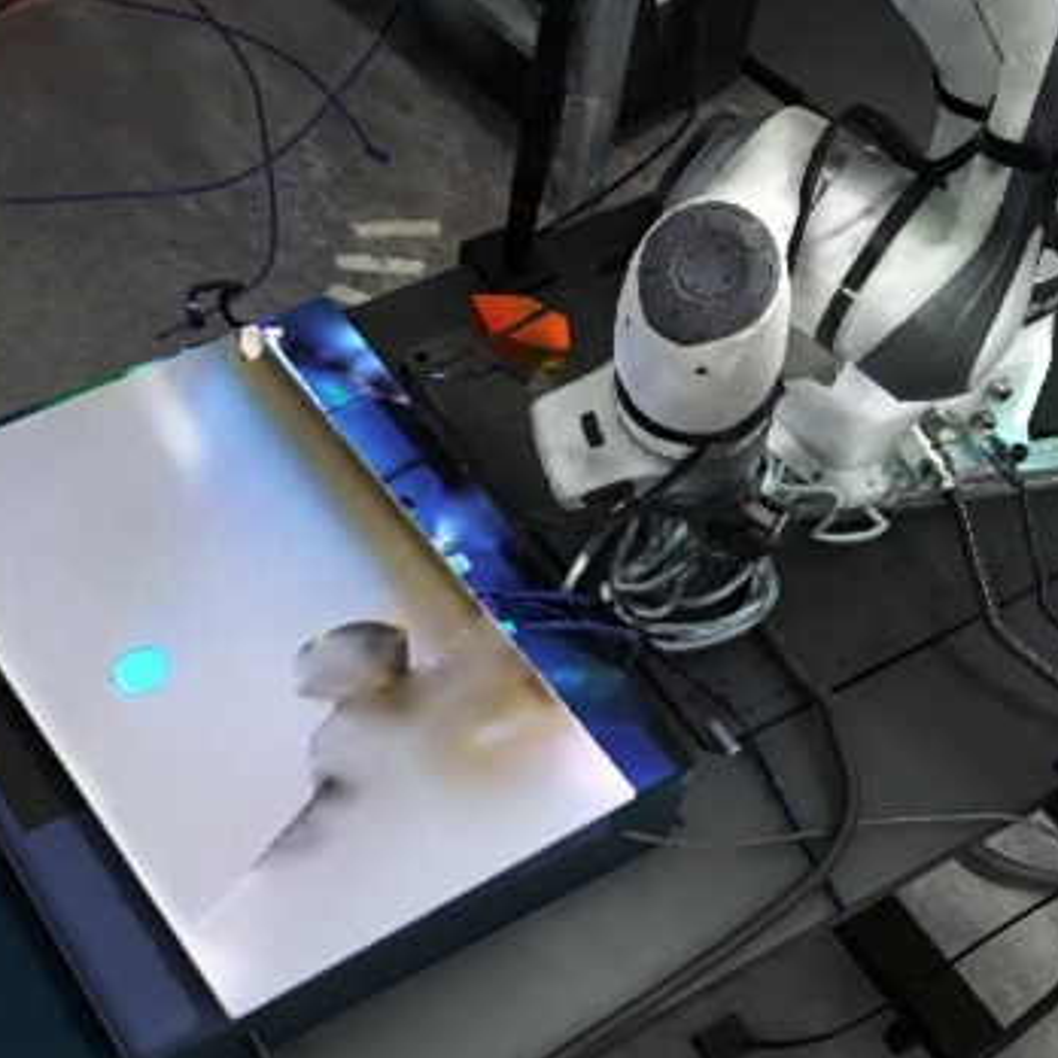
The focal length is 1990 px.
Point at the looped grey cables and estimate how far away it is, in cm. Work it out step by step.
Location: (664, 542)
Opposite edges: (611, 557), (760, 620)
Size in pixels = √((760 - 611)² + (620 - 557)²) = 162 px
Actual size ≈ 10.4 cm
Depth = focal length × actual size / size in pixels = 1990 × 10.4 / 162 = 127.8 cm
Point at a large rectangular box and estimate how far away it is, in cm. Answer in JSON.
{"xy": [186, 615], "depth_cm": 110.8}
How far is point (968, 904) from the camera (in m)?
2.09
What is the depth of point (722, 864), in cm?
121.7
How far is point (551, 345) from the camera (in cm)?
139.7
